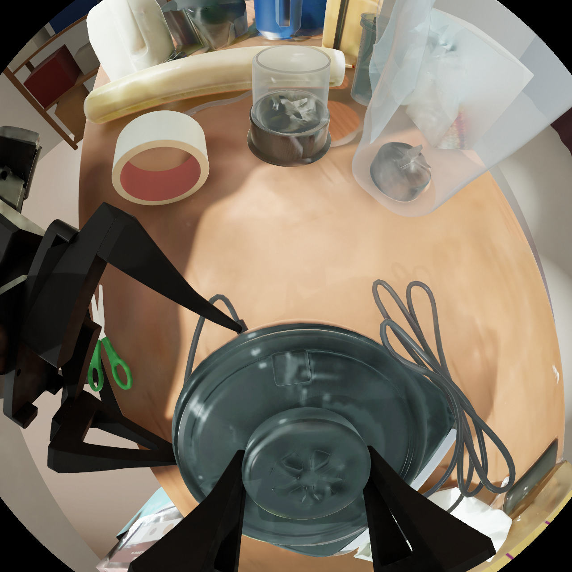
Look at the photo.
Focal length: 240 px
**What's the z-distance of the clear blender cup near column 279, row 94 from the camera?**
16.3 centimetres, roughly.

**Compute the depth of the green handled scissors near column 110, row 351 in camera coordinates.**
Estimated at 20.1 centimetres.

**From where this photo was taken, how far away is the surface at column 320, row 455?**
I'd say 8.5 centimetres.

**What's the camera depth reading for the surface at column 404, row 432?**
Estimated at 10.0 centimetres.

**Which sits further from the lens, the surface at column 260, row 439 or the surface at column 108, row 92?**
I think the surface at column 108, row 92.

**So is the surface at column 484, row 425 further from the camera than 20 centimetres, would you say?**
No

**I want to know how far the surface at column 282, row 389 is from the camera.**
Close to 10.4 centimetres.

